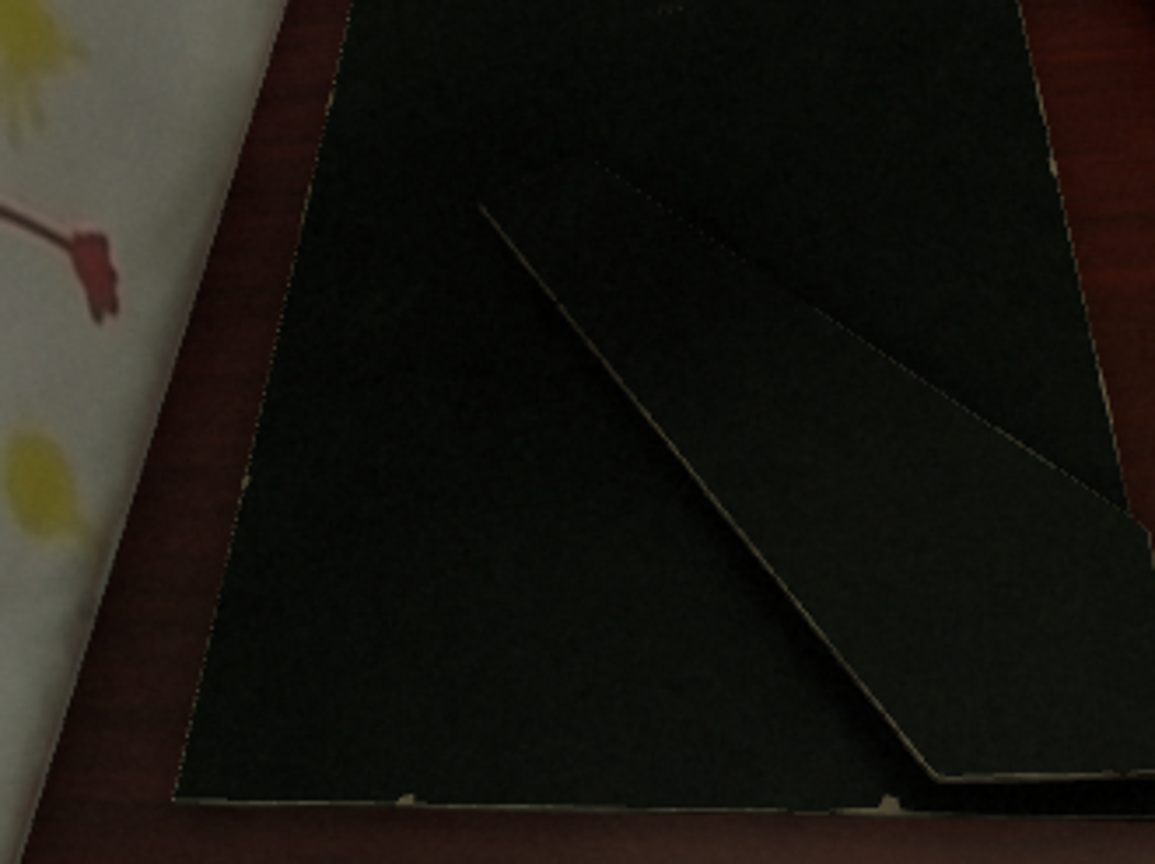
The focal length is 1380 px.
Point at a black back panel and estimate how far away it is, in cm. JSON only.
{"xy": [642, 285], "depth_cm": 34.7}
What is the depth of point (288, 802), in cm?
28.7
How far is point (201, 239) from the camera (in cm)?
39.0
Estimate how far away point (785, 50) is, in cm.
39.8
